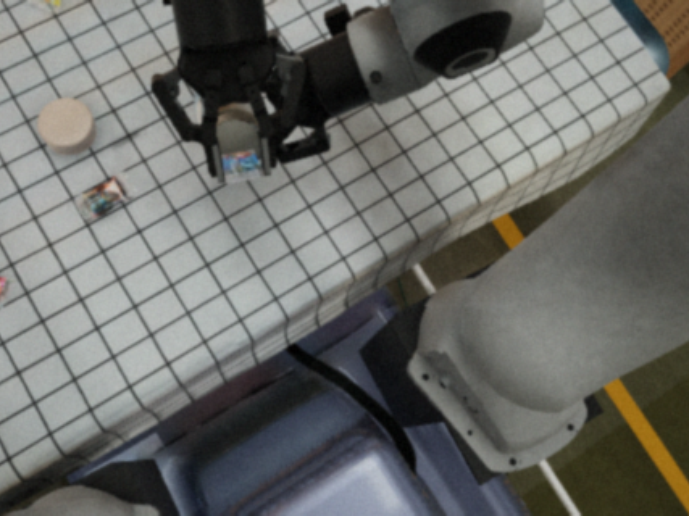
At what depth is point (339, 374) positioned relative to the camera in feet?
3.060

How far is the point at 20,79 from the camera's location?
0.844 meters

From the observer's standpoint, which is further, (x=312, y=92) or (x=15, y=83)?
(x=15, y=83)

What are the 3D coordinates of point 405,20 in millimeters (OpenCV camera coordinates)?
(51, -198, 581)

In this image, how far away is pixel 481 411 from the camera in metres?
0.748

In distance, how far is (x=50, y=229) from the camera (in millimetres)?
800

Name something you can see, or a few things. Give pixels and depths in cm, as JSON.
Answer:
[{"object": "brown wrapped candy", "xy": [99, 207], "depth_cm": 80.7}, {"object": "blue wrapped candy", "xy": [244, 166], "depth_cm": 64.9}]

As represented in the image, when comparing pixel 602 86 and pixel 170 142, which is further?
pixel 602 86

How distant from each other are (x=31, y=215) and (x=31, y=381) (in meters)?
0.193

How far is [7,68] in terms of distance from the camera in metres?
0.846

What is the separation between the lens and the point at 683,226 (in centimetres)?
34.2

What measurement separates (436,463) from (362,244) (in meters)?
0.469

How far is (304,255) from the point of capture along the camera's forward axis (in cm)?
82.9

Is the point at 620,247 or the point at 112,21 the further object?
the point at 112,21

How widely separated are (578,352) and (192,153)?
0.562 meters

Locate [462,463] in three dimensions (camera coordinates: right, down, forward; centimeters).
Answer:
(18.8, 32.8, 111.8)

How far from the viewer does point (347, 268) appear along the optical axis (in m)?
0.831

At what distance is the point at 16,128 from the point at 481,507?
87.0 centimetres
